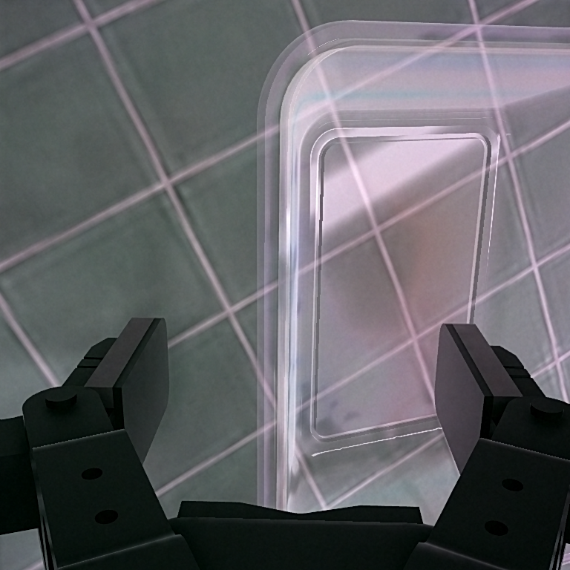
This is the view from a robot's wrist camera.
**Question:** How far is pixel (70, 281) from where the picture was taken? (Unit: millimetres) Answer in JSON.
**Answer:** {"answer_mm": 167}

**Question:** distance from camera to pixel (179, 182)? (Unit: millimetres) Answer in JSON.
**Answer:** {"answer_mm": 169}

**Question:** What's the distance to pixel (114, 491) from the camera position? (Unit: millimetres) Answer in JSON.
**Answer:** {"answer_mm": 80}

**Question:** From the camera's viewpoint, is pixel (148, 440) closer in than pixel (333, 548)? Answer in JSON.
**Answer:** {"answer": false}

